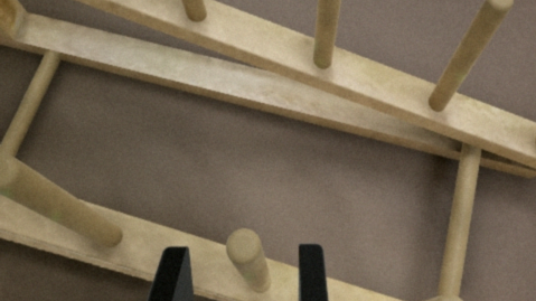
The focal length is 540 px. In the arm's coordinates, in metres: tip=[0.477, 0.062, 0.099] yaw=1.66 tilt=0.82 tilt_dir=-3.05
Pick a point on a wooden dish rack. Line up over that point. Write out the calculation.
Wooden dish rack: pixel (478, 137)
Going straight down, the gripper lands at: (254, 289)
Gap right in the image ≈ 0.097 m
Gap up in the image ≈ 0.069 m
Image right, in the arm's axes = (cos(yaw), sin(yaw)) = (cos(1.66), sin(1.66)) = (-0.089, 0.996)
Image up, in the arm's axes = (-sin(yaw), cos(yaw)) = (-0.996, -0.089)
Move = gap right · image right + gap up · image up = 0.097 · (-0.089, 0.996) + 0.069 · (-0.996, -0.089) = (-0.077, 0.090) m
Target = tip + move = (0.477, 0.062) + (-0.077, 0.090) = (0.400, 0.152) m
Distance to move = √((-0.077)² + 0.090²) = 0.118 m
Lined up before moving (within 0.02 m)? 0.118 ≥ 0.02, so no
